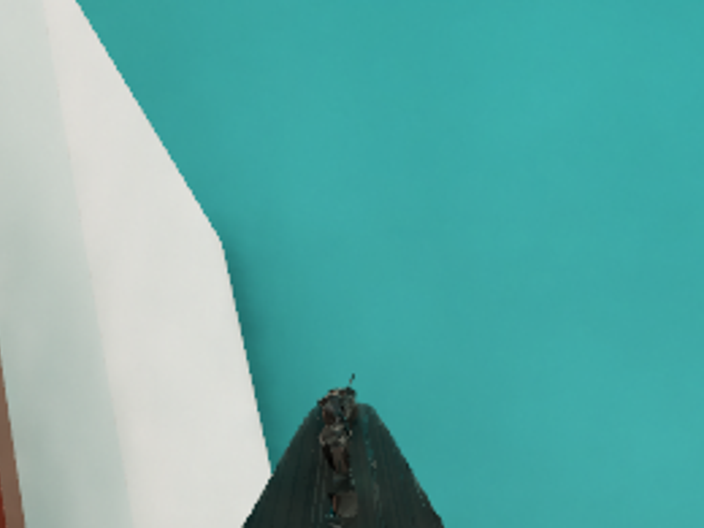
Could you estimate how far the spot at column 518, row 190 is from the camera? Tell me briefly.
Approximately 374 millimetres.
The spot at column 47, row 274 to the spot at column 301, row 63, how far? Tell me briefly.
Around 278 millimetres.
How far would I have to move to get from the spot at column 364, row 407 to the spot at column 518, row 190 in a straight line? Tell me briefly.
I get 282 millimetres.
Length of the straight line joining the spot at column 694, row 112 and the spot at column 310, row 307? Tell me briefly.
Straight line: 164 millimetres.
Does the spot at column 364, row 407 sit beyond the 68 millimetres mark from the camera?
Yes
Between the spot at column 694, row 112 and the spot at column 47, row 274, which is at greater depth? Tell me briefly.
the spot at column 694, row 112
i need the depth for the spot at column 301, row 63
Tell me briefly.
I'd estimate 383 millimetres.
In this image, which is closer: the spot at column 310, row 307 or the spot at column 120, row 429? Tell me briefly.
The spot at column 120, row 429 is nearer the lens.
